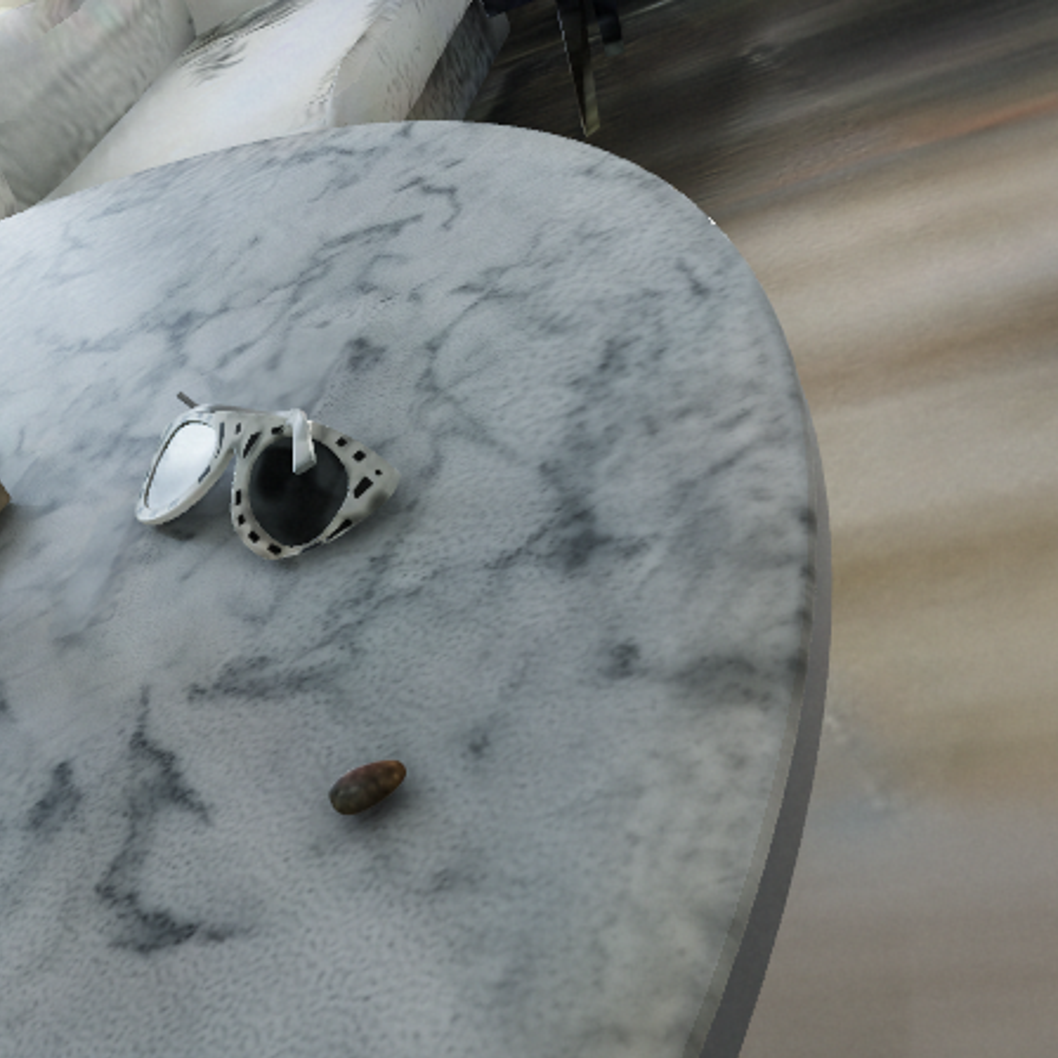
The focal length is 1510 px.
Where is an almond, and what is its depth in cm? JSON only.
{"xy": [355, 797], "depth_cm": 35.4}
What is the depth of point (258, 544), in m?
0.475
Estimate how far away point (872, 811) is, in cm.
126.7
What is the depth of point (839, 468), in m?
1.660
